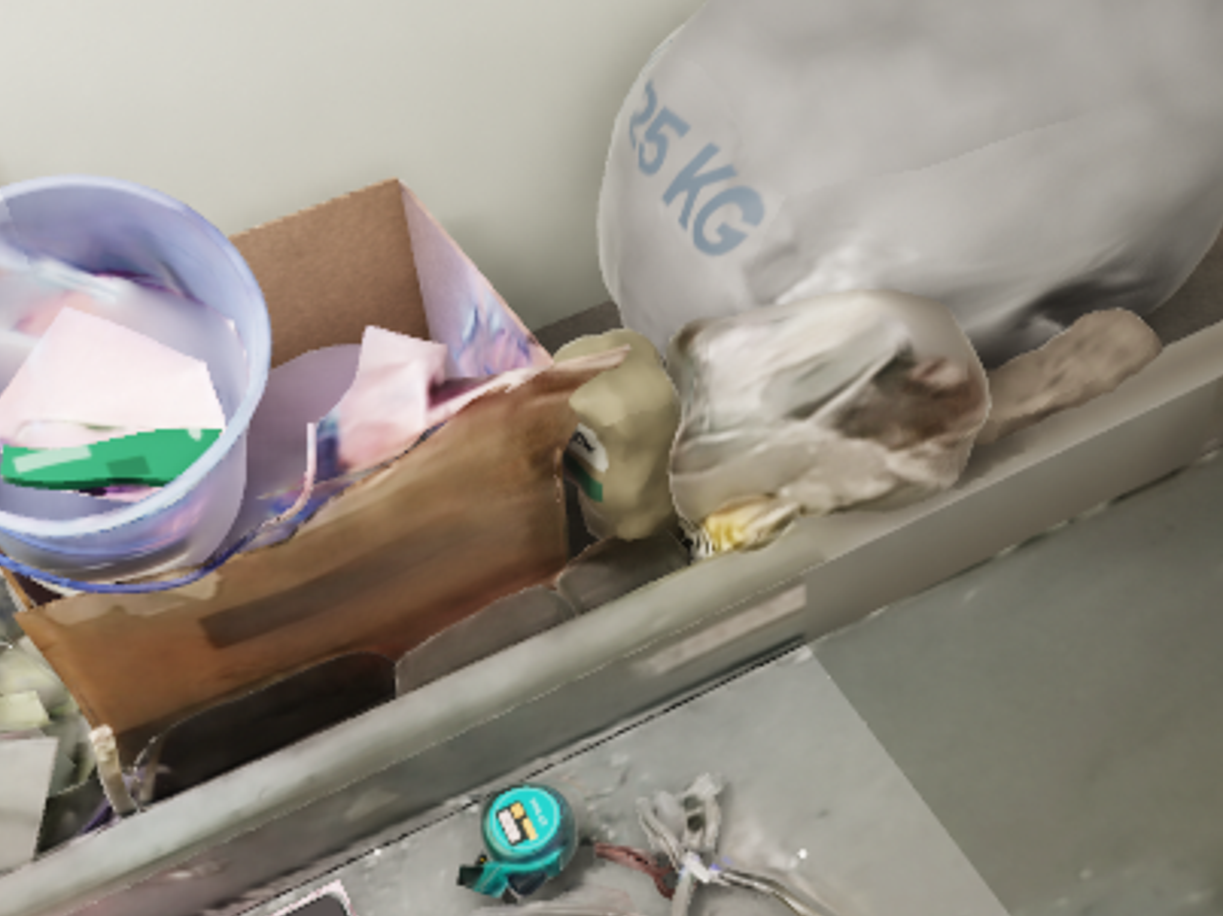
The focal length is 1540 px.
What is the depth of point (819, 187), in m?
1.039
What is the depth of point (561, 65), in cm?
120.6
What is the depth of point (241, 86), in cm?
109.4
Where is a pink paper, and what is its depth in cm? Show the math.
Location: (92, 369)
Edges: (9, 383), (206, 363)
Apparent span = √((206 − 9)² + (383 − 363)²) = 198 px
Actual span ≈ 12.3 cm
Depth = focal length × actual span / apparent span = 1540 × 12.3 / 198 = 95.7 cm
